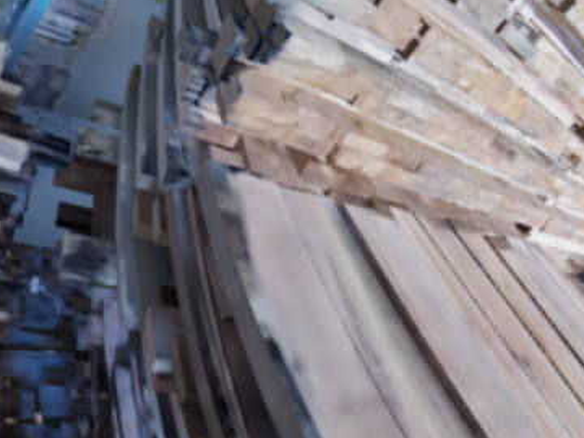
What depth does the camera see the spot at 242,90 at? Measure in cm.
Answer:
33.7
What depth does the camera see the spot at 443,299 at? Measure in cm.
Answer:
32.5
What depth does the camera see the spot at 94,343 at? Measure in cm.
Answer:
60.8
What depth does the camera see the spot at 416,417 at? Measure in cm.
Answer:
22.9
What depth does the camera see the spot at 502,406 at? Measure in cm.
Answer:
25.6
